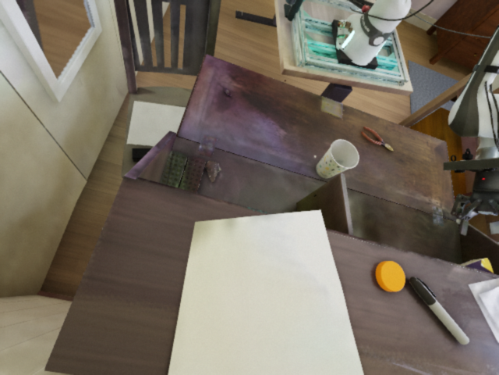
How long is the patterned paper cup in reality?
12 cm.
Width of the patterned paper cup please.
8 cm.
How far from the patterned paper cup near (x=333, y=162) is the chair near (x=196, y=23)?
71 cm.
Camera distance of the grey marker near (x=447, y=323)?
48 cm.
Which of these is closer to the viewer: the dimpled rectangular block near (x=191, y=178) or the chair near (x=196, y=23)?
The dimpled rectangular block.
